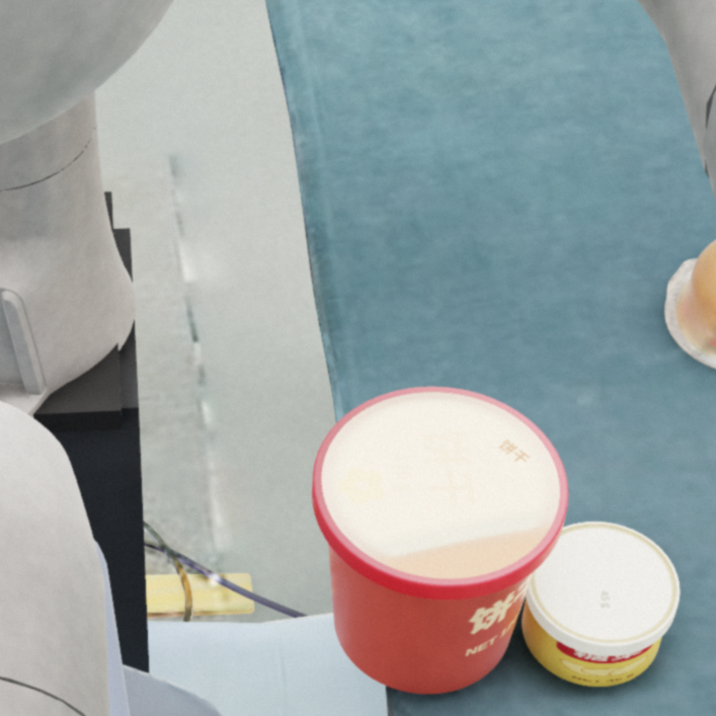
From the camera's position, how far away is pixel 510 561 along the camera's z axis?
94.6 centimetres

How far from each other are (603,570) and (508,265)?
25.4 cm

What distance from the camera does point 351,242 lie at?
1236 mm

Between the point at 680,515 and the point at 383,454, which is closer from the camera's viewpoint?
the point at 383,454

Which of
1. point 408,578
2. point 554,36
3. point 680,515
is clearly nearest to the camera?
point 408,578

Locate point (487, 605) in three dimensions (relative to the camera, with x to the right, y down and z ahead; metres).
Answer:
(0.060, 0.114, 0.968)

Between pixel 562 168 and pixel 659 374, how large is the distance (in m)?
0.17

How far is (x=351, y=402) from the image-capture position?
115.2 centimetres

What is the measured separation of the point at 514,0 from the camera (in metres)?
1.40

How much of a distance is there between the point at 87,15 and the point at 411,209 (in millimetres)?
912

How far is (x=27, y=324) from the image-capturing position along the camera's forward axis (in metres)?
1.08

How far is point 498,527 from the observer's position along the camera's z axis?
958 mm

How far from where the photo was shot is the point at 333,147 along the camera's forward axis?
4.233 feet

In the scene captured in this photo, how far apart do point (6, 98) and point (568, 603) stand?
0.70 meters

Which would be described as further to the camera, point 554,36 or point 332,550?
point 554,36

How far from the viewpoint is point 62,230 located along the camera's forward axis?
107.5 cm

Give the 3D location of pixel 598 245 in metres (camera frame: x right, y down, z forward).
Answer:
(0.142, -0.067, 1.245)

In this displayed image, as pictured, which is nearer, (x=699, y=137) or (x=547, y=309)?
(x=699, y=137)

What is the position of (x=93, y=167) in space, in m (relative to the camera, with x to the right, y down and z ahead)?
(-0.136, -0.098, 1.081)

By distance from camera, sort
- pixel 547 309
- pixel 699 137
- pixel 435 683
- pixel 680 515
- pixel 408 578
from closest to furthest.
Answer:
pixel 699 137 → pixel 408 578 → pixel 435 683 → pixel 680 515 → pixel 547 309

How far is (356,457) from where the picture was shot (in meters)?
0.98

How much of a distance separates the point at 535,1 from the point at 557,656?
533 millimetres

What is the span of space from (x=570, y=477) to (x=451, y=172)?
0.24 m
